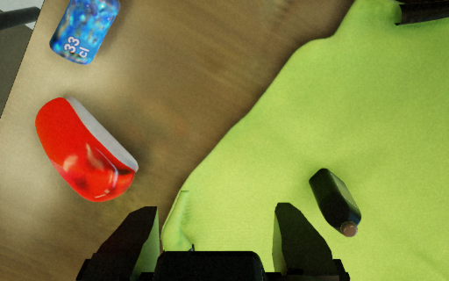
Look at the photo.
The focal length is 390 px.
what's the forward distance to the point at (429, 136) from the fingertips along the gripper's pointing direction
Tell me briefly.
61 millimeters in the pointing direction.
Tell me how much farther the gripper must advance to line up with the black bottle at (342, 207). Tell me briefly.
22 millimeters in the pointing direction.
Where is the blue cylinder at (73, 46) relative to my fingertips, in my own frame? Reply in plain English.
69 millimeters left, 72 millimeters up and 41 millimeters forward in the gripper frame.
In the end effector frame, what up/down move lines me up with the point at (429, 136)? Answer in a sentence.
You need 17 millimeters up.
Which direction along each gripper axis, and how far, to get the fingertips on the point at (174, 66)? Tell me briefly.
Estimate: 23 millimeters left, 58 millimeters up and 63 millimeters forward.
